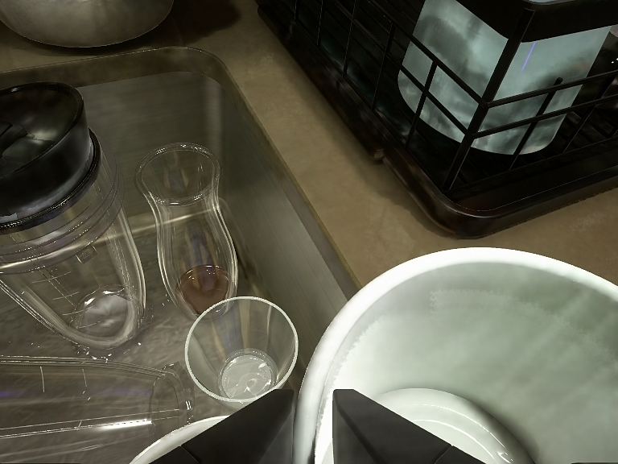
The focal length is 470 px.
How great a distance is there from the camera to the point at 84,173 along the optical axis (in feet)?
0.820

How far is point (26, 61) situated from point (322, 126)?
0.661ft

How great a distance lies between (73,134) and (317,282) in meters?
0.164

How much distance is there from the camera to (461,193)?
26.2 cm

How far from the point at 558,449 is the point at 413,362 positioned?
4.6 centimetres

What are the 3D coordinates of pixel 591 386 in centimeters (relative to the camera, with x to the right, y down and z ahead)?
(7.0, 3.8, 11.6)

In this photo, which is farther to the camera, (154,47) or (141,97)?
(141,97)

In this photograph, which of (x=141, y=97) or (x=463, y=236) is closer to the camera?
(x=463, y=236)

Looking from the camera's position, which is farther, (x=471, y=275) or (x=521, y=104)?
(x=521, y=104)

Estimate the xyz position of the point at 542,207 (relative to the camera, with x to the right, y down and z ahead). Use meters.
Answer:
(0.127, -0.013, 0.252)

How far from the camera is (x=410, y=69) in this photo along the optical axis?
27.7 centimetres

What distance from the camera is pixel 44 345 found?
1.262 ft

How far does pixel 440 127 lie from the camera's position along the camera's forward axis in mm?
267

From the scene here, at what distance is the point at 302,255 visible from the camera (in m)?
0.316

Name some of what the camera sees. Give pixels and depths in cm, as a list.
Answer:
- clear drinking glass (183, 223): 30.2 cm
- clear jar (96, 307): 31.2 cm
- small glass (222, 362): 36.9 cm

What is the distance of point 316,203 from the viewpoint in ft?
0.837

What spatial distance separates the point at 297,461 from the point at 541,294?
0.230 ft

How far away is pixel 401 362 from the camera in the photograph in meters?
0.133
